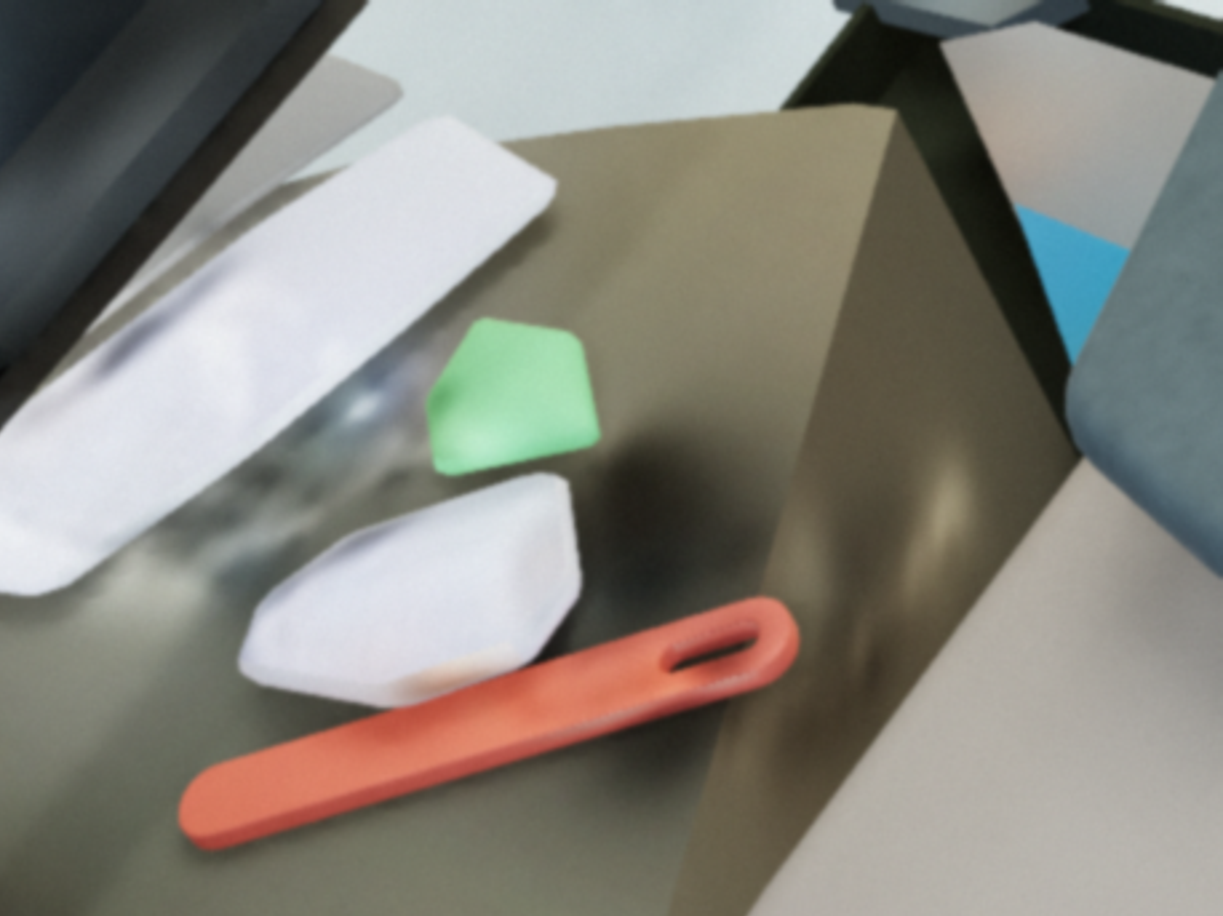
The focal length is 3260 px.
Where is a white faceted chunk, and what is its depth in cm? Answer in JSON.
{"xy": [503, 572], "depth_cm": 80.7}
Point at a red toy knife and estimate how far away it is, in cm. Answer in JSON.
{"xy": [628, 676], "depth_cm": 79.1}
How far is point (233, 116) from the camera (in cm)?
57.1
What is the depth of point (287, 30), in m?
0.550
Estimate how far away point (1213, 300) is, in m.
0.677
